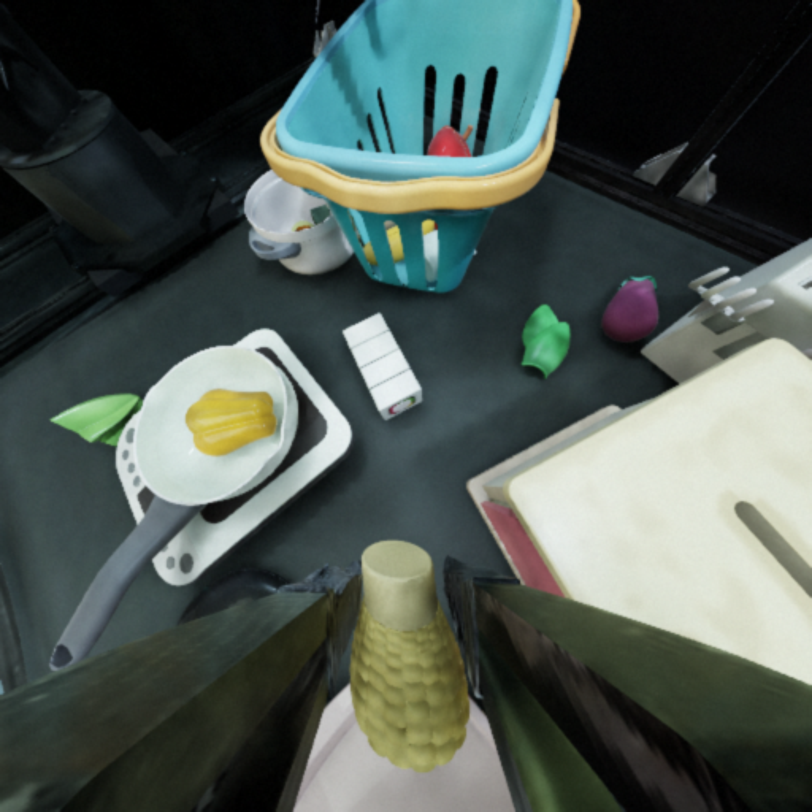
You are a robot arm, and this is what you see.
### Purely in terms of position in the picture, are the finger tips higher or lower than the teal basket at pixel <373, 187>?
Lower

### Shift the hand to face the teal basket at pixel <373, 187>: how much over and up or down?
Left: 1.7 centimeters, then up: 18.3 centimeters

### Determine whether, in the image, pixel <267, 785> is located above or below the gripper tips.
Below

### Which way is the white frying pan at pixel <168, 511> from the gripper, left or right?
Left

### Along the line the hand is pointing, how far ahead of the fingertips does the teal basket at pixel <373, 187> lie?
About 4.0 centimeters

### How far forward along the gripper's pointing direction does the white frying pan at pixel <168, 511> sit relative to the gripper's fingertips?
About 7.0 centimeters

